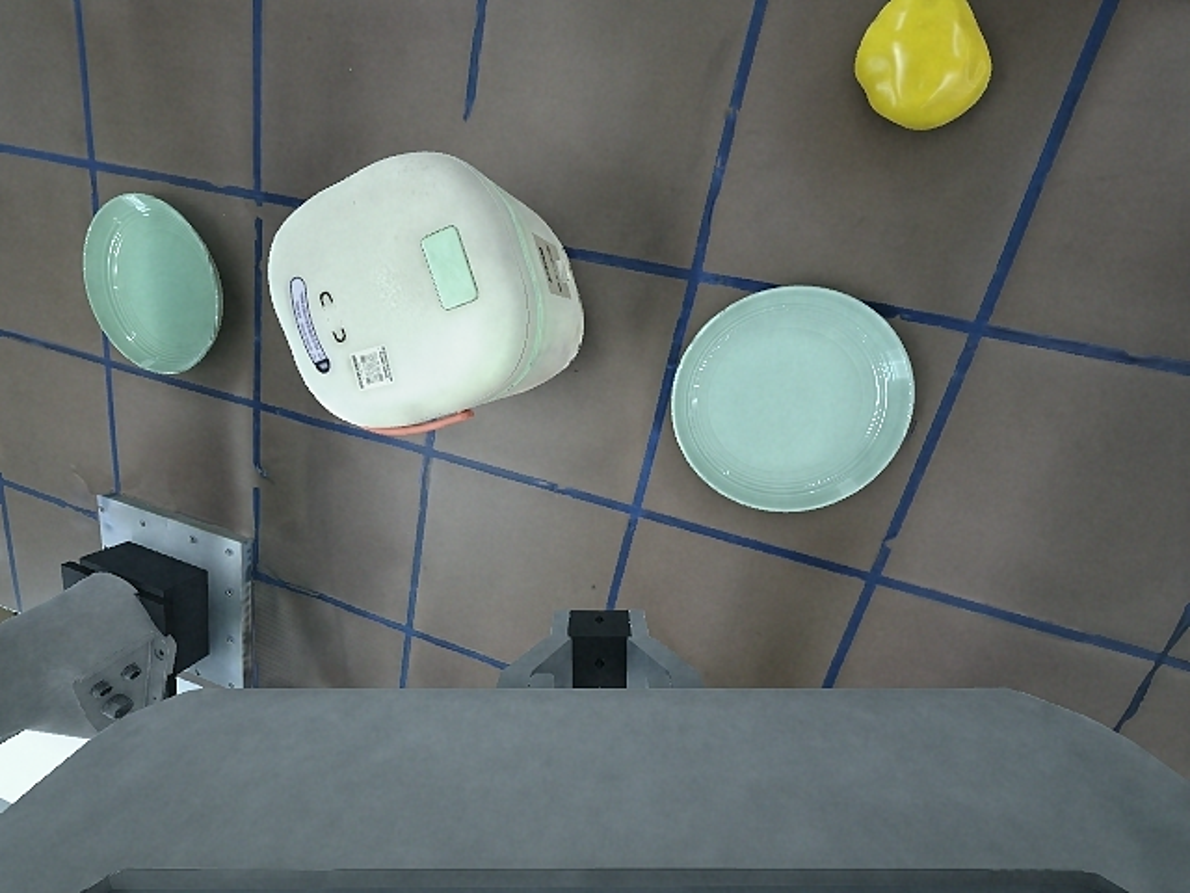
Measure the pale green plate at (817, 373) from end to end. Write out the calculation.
Physical size ≈ 19.9 cm
Edges: (793, 286), (793, 511)
Apparent size = 511 - 286 = 225 px
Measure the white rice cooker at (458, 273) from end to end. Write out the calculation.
Physical size ≈ 20.5 cm
Edges: (293, 353), (550, 229)
Apparent size = √((550 - 293)² + (353 - 229)²) = 285 px
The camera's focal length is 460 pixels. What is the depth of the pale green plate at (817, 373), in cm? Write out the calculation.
Depth = focal length × physical size / apparent size = 460 × 19.9 / 225 = 40.7 cm
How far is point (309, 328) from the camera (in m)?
0.317
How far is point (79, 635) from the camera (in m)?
0.533
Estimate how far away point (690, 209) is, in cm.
41.6
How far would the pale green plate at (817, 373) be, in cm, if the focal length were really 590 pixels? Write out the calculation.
Depth = focal length × physical size / apparent size = 590 × 19.9 / 225 = 52.2 cm
